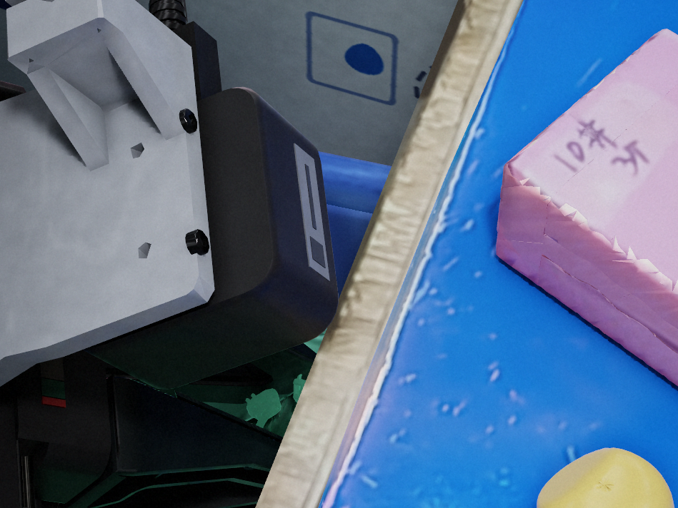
Q1. Give the 3D distance separating the point at <279, 36> and the point at <428, 248>. (Unit: cm) Format: JSON
A1. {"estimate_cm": 31.4}

Q2. How far does the camera sit from the point at <191, 399> in cm? Format: JSON
A2. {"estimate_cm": 39.8}

Q3. How much extra distance from the camera does the point at <310, 81> have compared with the point at <503, 394> in cm? Format: JSON
A3. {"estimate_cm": 33.5}

Q4. How far off is the point at <308, 206> from whoever took this picture in cm? Format: JSON
A4. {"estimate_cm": 34.4}

Q5. Where along the depth axis is the point at <428, 248>, counting from the camera in cm? Format: JSON
A5. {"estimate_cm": 35.7}

